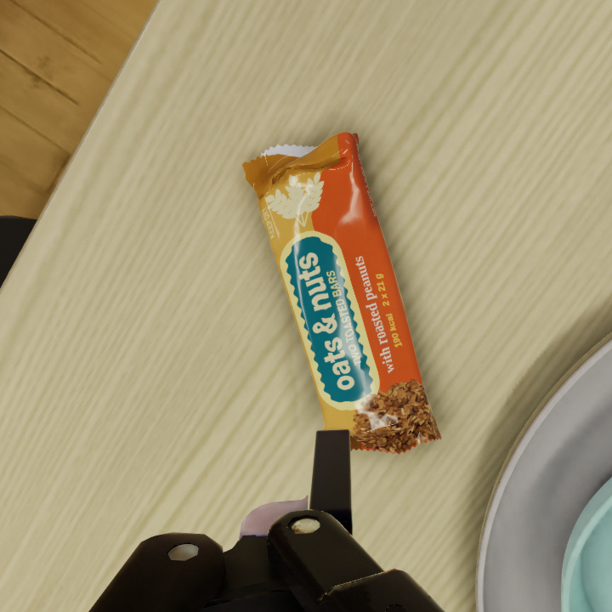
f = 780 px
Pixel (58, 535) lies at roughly 32.5 cm from the camera.
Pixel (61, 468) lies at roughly 31.8 cm from the camera.
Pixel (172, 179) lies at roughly 29.0 cm from the camera.
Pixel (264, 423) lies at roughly 30.9 cm from the camera.
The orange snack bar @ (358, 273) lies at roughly 27.4 cm from the camera.
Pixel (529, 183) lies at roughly 28.4 cm from the camera.
